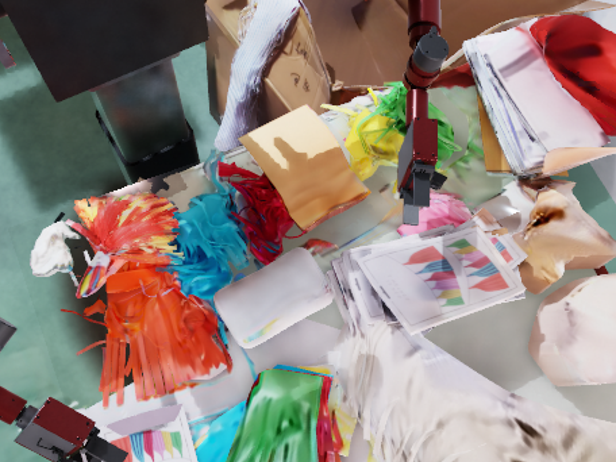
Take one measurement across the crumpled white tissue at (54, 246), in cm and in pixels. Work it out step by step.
True size ~ 11.1 cm
Endpoints: (47, 276), (62, 221)
Size in pixels = sqrt((62 - 47)**2 + (276 - 221)**2) = 57 px
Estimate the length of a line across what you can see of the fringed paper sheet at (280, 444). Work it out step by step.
True size ~ 14.8 cm
Endpoints: (235, 437), (316, 451)
Size in pixels = sqrt((316 - 235)**2 + (451 - 437)**2) = 82 px
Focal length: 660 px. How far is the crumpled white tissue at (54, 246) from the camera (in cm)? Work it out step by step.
Depth = focal length * true size / size in pixels = 660 * 11.1 / 57 = 128.5 cm
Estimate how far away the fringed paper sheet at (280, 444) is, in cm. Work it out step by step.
Depth = focal length * true size / size in pixels = 660 * 14.8 / 82 = 119.1 cm
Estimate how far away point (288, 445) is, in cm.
117.7
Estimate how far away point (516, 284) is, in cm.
124.1
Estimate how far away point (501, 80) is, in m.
1.46
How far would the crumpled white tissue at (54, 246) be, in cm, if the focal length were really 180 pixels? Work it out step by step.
Depth = focal length * true size / size in pixels = 180 * 11.1 / 57 = 35.1 cm
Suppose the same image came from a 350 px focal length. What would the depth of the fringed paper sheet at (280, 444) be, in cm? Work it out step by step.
Depth = focal length * true size / size in pixels = 350 * 14.8 / 82 = 63.2 cm
